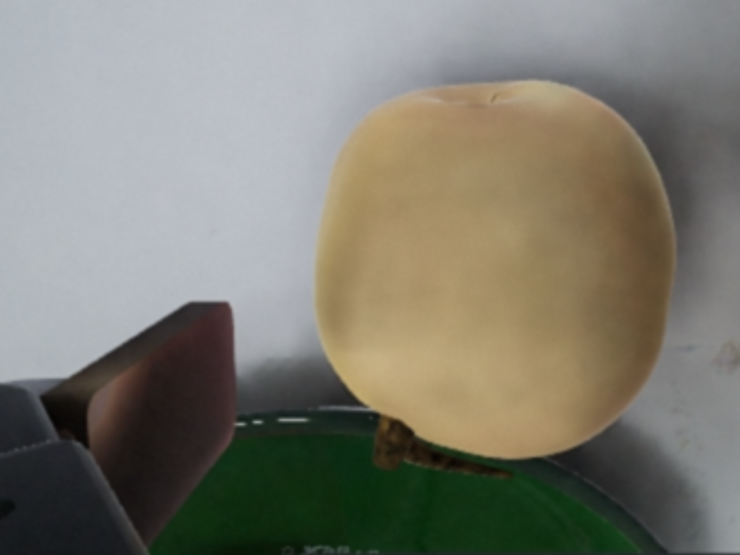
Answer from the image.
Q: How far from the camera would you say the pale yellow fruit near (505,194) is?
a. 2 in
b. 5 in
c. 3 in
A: b
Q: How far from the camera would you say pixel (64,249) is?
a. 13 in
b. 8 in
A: b
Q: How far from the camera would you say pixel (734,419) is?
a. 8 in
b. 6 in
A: a
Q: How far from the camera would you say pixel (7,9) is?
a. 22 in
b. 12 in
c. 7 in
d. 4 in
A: c
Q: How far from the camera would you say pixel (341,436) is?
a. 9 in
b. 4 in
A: a
